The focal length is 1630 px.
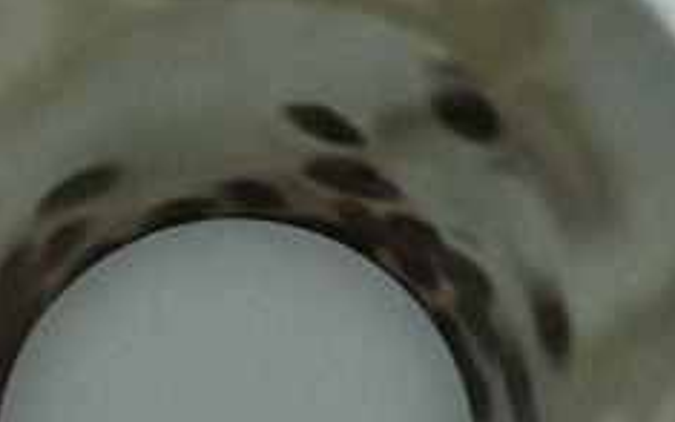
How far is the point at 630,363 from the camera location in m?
0.142

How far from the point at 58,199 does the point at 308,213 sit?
0.111 ft

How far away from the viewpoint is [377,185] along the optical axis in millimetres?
182

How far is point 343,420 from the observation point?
195 mm

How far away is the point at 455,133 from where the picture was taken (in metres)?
0.161

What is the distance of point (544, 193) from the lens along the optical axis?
0.153m

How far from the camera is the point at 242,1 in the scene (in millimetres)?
151

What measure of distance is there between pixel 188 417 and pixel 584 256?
0.207 ft

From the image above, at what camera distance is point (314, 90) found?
16.6cm

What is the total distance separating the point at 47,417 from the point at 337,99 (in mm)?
56

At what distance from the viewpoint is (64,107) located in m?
0.160

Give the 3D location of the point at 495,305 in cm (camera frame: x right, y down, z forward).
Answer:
(1.7, 1.0, 17.8)

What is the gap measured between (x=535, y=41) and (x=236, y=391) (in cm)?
7.4

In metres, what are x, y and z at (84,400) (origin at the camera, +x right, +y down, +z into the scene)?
(-0.030, 0.023, 0.194)

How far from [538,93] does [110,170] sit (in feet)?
0.182

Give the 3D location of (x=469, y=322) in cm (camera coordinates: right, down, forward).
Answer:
(1.5, 1.3, 18.8)

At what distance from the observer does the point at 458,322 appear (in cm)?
19.2
